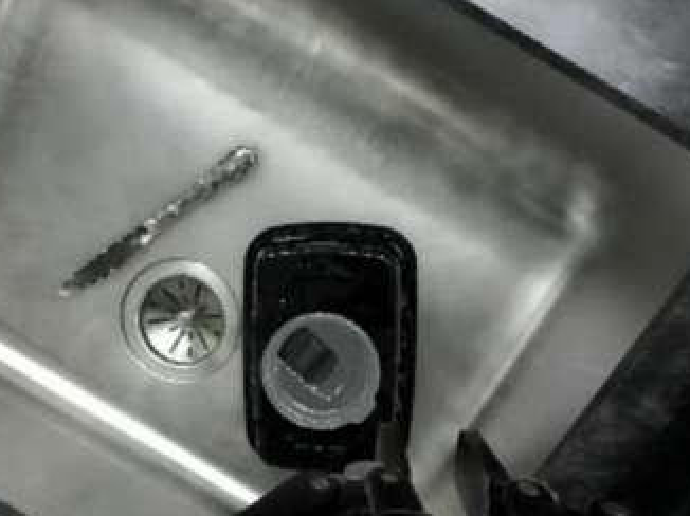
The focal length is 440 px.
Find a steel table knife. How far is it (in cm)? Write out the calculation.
Position in the image: (89, 275)
Endpoints: (65, 295), (255, 148)
Size in pixels = √((255 - 65)² + (295 - 148)²) = 240 px
True size ≈ 22.2 cm
Depth = focal length · true size / size in pixels = 440 · 22.2 / 240 = 40.7 cm
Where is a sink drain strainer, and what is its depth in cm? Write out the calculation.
Position in the image: (176, 326)
Endpoints: (184, 275), (184, 361)
Size in pixels = 361 - 275 = 86 px
True size ≈ 8.2 cm
Depth = focal length · true size / size in pixels = 440 · 8.2 / 86 = 42.0 cm
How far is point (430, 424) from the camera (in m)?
0.394
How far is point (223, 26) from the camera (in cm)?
36.0
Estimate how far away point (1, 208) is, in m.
0.400
